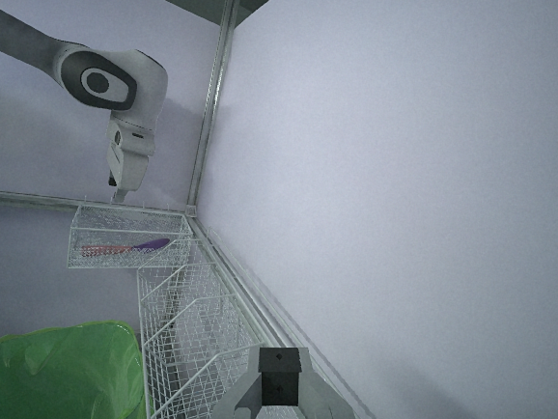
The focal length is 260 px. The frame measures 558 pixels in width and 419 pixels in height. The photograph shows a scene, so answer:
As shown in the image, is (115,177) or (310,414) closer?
(310,414)

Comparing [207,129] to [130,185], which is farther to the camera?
[207,129]

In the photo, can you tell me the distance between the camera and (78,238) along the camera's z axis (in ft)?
2.12

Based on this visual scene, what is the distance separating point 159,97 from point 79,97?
13.6cm

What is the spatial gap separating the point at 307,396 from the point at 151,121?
1.838 feet

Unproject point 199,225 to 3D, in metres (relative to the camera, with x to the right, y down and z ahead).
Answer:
(-0.224, 0.043, 0.700)

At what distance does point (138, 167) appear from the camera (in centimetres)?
48.6

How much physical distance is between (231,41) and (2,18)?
0.45m

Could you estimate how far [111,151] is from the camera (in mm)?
570

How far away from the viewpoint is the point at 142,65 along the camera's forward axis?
463 millimetres

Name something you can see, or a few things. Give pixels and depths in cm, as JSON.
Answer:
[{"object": "white wire basket", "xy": [164, 407], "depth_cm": 29.3}, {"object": "white mesh basket", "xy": [127, 212], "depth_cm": 68.1}]

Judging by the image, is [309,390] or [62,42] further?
[62,42]

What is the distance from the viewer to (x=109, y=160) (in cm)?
56.9

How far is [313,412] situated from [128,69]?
564 millimetres

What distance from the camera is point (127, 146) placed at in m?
0.47

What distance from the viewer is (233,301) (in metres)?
0.44

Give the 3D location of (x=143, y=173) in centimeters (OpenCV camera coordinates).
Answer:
(-27.2, -7.3, 49.5)

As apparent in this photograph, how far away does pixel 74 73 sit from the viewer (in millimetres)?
397
